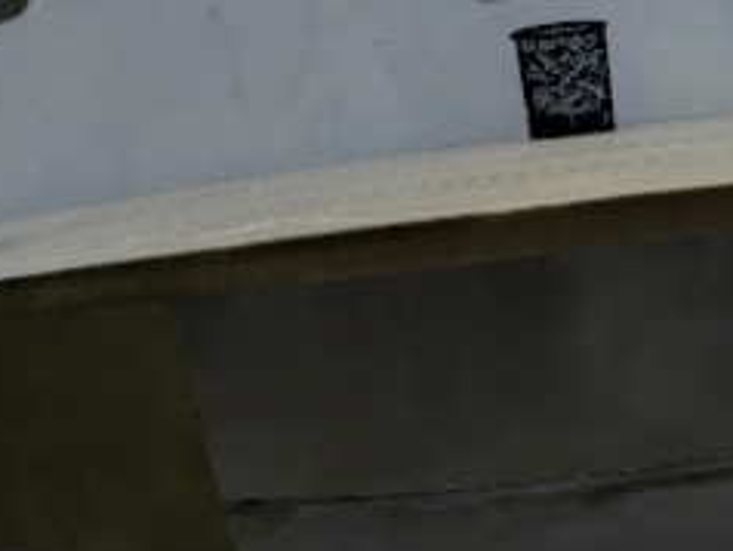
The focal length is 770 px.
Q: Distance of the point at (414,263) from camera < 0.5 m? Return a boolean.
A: true
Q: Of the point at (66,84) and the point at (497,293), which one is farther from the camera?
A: the point at (66,84)
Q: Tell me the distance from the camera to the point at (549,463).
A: 0.330 m
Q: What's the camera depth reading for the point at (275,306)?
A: 0.340 m
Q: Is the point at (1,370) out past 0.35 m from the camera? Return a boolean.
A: true
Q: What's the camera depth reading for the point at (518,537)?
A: 0.340 m
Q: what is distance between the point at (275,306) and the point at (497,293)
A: 0.098 m
